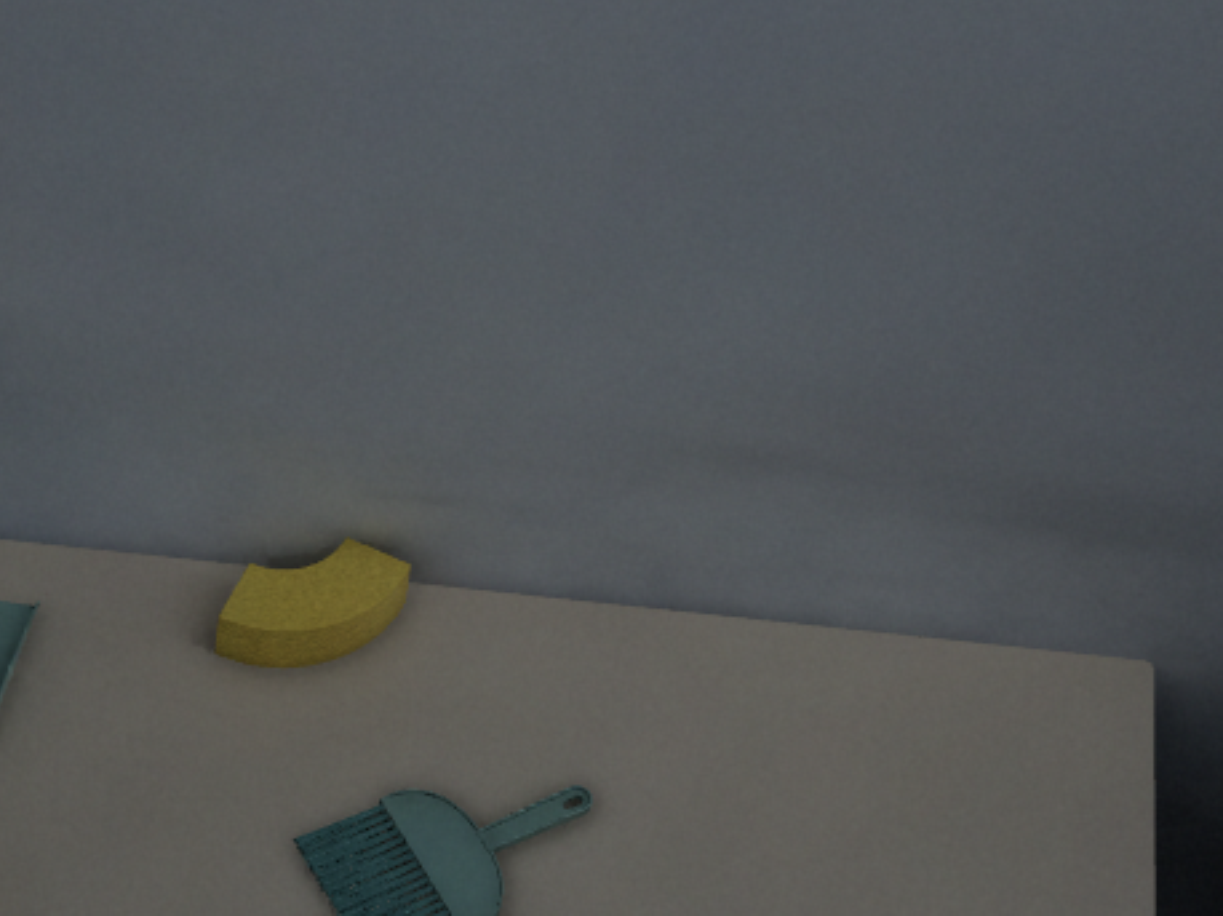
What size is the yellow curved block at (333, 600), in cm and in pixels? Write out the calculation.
True span ~ 13.6 cm
Edges: (216, 632), (408, 580)
Span in pixels = sqrt((408 - 216)**2 + (632 - 580)**2) = 199 px
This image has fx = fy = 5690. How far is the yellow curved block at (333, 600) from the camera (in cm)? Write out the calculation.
Depth = focal length * true span / span in pixels = 5690 * 13.6 / 199 = 388.9 cm
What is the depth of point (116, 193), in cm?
358.3
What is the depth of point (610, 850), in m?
3.808
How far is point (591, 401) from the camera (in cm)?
372.4
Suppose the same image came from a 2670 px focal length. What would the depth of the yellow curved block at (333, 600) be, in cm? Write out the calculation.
Depth = focal length * true span / span in pixels = 2670 * 13.6 / 199 = 182.5 cm
